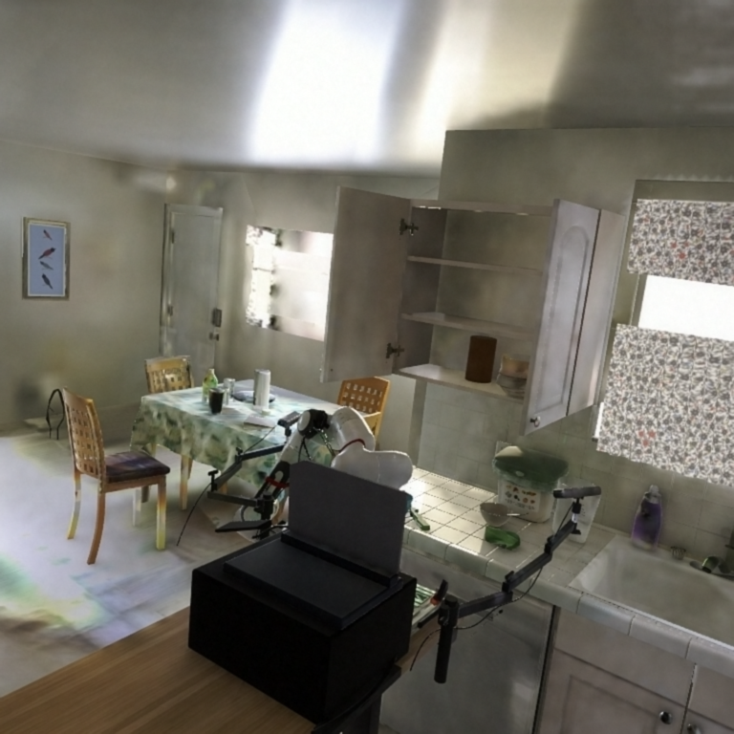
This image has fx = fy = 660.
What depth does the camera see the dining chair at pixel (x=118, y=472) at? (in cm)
371
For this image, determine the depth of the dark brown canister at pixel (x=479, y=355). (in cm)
266
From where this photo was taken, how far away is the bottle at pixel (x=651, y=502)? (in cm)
242
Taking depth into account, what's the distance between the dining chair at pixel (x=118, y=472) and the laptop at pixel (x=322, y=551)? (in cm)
241
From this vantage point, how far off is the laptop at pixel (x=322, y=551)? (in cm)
168
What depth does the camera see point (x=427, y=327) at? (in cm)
294
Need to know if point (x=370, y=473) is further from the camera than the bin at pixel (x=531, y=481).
No.
